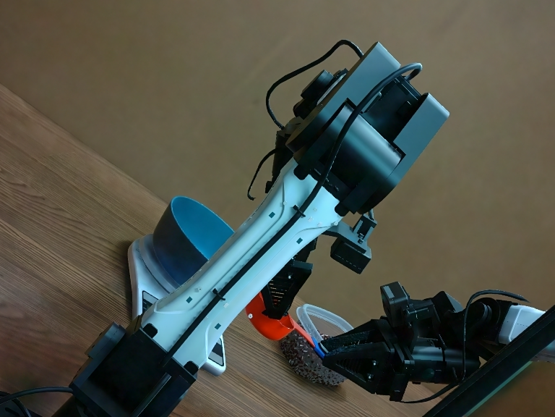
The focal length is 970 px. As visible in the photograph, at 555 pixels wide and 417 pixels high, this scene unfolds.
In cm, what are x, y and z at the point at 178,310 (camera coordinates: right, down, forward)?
(-8.4, 8.7, 83.0)

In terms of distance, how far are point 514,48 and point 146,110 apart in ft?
2.015

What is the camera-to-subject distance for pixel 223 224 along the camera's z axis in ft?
4.713

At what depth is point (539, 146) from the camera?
5.623ft

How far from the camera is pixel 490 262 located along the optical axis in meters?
1.822

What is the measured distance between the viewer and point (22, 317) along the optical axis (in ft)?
3.475

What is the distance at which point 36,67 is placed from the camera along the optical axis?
1492 millimetres

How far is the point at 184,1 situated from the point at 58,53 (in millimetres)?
209

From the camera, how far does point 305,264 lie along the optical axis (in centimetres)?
108.3

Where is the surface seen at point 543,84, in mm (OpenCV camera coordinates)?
(452, -211, 1654)

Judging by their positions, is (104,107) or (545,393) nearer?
(104,107)

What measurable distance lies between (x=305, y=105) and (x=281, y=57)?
495 millimetres

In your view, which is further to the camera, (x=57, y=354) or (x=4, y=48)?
(x=4, y=48)

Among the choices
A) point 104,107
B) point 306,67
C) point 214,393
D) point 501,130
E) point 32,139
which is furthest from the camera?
point 501,130

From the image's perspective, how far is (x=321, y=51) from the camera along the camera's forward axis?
61.28 inches

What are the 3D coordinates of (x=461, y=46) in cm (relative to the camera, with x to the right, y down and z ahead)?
(30.1, -26.5, 159.4)

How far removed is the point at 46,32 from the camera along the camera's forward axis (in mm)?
1468

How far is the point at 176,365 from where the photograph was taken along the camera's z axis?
2.733ft

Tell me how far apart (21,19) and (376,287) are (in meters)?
0.794

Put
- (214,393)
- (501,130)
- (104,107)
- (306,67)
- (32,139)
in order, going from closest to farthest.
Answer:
1. (306,67)
2. (214,393)
3. (32,139)
4. (104,107)
5. (501,130)

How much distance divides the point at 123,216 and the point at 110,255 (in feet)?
0.457

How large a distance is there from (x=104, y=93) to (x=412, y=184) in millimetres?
559

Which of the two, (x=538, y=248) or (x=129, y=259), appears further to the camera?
(x=538, y=248)
